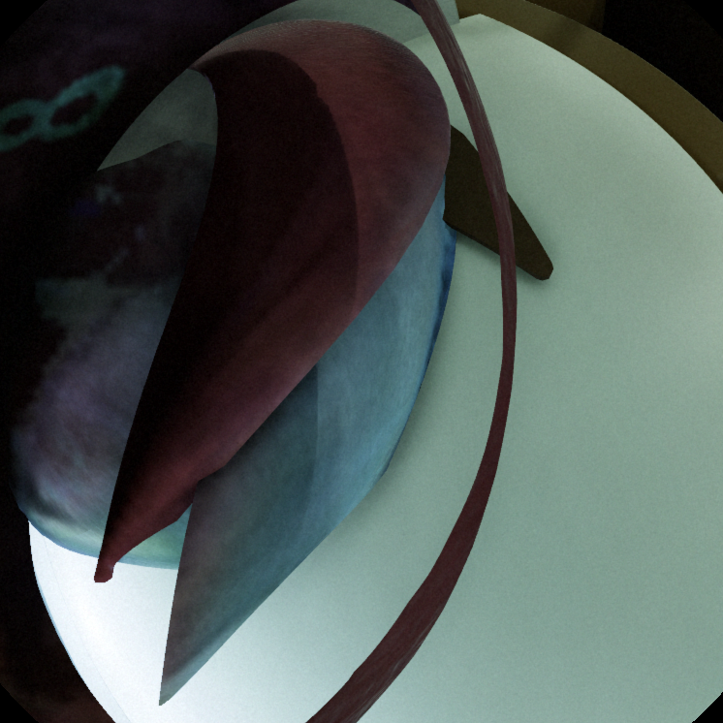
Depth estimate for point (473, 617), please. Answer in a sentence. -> It's about 0.070 m away.
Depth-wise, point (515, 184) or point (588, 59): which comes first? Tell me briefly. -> Point (515, 184).
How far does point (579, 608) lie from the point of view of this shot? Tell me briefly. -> Depth: 0.060 m.
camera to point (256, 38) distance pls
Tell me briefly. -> Approximately 0.070 m.
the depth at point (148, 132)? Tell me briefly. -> About 0.109 m from the camera.
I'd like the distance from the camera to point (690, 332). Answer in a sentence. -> It's 0.061 m away.
